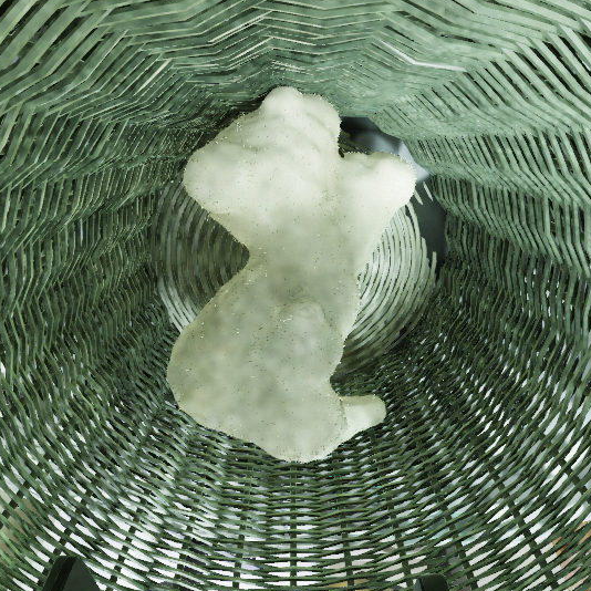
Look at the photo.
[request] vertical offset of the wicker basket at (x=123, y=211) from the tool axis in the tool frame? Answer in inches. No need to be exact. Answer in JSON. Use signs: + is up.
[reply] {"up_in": 3}
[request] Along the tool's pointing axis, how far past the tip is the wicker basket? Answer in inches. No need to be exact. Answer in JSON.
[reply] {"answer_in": 5}
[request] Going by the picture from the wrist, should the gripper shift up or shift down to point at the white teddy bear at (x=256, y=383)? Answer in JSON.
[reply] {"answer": "up"}
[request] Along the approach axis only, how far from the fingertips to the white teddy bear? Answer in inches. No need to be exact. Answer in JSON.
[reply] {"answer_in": 3}
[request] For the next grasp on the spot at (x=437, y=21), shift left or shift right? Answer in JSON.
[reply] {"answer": "right"}
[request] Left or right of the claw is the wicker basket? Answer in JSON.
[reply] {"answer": "left"}
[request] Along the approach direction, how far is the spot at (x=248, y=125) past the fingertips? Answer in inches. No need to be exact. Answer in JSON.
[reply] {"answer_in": 4}
